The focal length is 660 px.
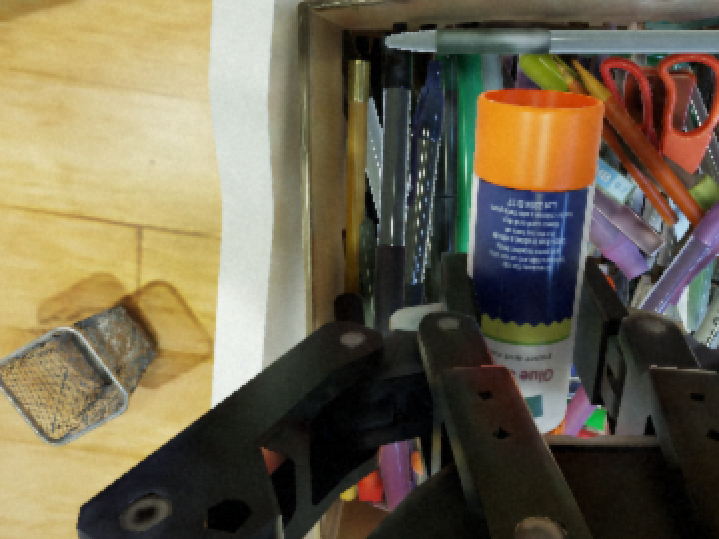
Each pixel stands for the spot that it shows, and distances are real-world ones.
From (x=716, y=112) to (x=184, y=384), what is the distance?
64.7 centimetres

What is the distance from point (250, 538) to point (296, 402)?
1.05 inches

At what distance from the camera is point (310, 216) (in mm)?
218

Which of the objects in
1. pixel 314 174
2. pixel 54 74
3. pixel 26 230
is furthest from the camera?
pixel 26 230

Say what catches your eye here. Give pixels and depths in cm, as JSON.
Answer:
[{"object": "red scissors", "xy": [684, 142], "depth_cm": 23.9}, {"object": "mesh pen cup", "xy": [122, 342], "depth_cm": 69.3}]

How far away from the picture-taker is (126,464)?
802mm

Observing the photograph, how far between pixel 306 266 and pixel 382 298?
37 millimetres

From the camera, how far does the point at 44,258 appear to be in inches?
28.86

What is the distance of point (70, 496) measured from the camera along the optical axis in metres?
0.82

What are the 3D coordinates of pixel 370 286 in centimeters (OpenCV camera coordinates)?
(0.6, 0.6, 26.1)

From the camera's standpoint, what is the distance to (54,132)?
0.69 meters

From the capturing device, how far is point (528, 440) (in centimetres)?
8.7

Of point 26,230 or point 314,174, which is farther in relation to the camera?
point 26,230

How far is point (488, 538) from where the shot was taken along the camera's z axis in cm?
7.3

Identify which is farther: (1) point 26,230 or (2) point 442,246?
(1) point 26,230

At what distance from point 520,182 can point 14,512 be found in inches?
34.64

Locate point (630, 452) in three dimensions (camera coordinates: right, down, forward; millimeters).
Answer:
(40, 27, 94)

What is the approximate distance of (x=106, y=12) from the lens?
2.119ft
